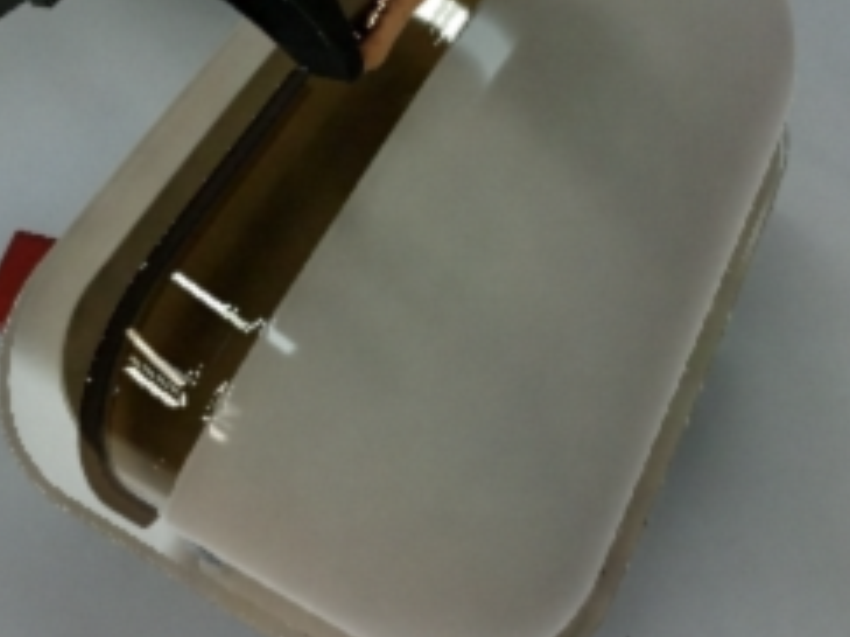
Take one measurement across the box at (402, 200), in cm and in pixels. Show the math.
Actual size ≈ 26.5 cm
Edge pixels: (195, 70), (700, 388)
Size in the image = √((700 − 195)² + (388 − 70)²) = 597 px
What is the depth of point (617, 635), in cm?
42.0
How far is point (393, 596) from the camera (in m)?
0.21
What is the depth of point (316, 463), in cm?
20.0
